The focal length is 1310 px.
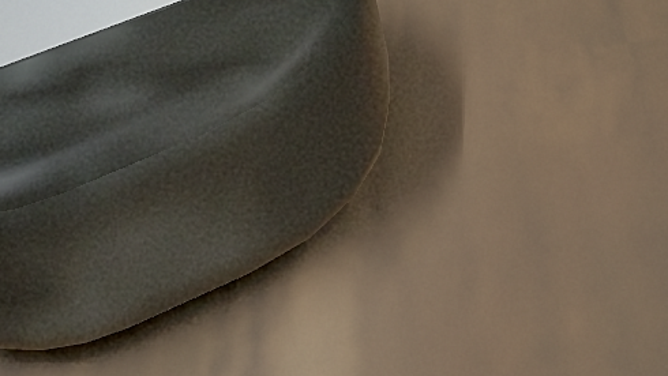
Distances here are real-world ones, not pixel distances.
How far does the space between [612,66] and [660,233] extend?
1.33 inches

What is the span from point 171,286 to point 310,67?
31 millimetres

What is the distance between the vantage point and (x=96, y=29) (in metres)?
0.16

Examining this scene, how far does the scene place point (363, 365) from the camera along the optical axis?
15.4 cm

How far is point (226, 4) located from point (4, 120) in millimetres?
30

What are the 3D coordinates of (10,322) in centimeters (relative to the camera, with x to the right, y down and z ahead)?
(-3.8, 1.6, 15.9)

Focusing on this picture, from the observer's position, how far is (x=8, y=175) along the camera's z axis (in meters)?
0.15

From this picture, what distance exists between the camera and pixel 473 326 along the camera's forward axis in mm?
155

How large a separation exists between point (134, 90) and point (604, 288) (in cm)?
6.0

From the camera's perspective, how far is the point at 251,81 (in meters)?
0.15

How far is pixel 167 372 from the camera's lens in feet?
0.53

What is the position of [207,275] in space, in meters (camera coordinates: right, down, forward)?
(-0.015, 0.011, 0.161)

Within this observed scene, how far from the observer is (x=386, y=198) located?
0.571 ft

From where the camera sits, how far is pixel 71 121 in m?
0.15

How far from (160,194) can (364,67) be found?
32 millimetres

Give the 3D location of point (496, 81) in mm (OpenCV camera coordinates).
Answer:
(23, -15, 187)

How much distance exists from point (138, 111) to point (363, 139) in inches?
1.24

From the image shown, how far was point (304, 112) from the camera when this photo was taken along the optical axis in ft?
0.51
